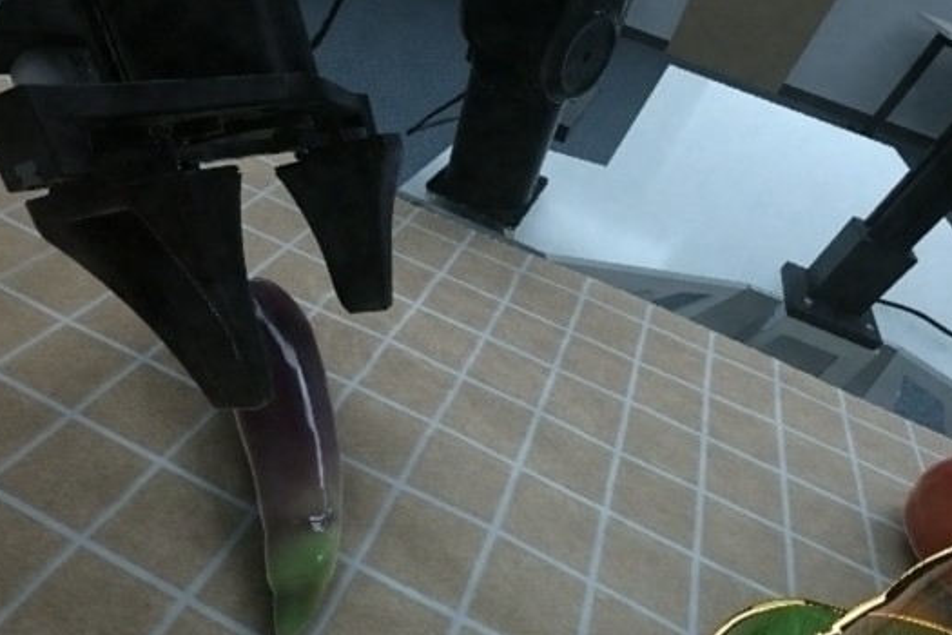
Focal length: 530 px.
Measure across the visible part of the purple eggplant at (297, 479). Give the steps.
Physical span ≈ 14.7 cm
Opposite edges: (259, 277), (320, 602)
Span in the image = sqrt((320 - 259)^2 + (602 - 277)^2) = 331 px
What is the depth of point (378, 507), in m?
0.233
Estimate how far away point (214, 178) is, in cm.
12.8
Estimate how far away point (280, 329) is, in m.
0.236
